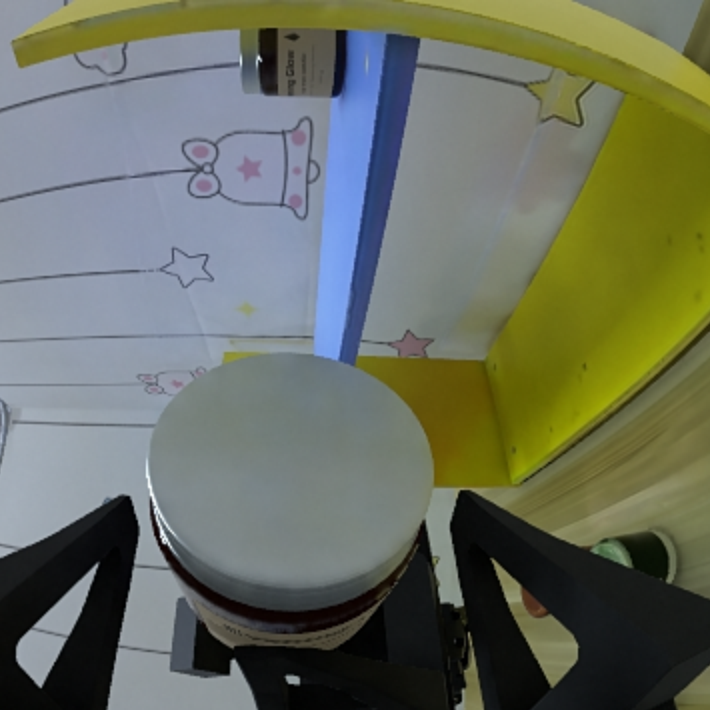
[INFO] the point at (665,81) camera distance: 99 mm
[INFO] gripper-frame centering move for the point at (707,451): 319 mm to the right and 67 mm down
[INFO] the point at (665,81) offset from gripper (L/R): 148 mm to the right
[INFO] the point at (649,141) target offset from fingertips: 299 mm to the right, 160 mm up and 219 mm forward
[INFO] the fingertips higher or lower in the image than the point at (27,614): Higher
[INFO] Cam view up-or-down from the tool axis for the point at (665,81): Up
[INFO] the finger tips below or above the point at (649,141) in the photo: Below
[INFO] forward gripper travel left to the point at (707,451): 96 mm
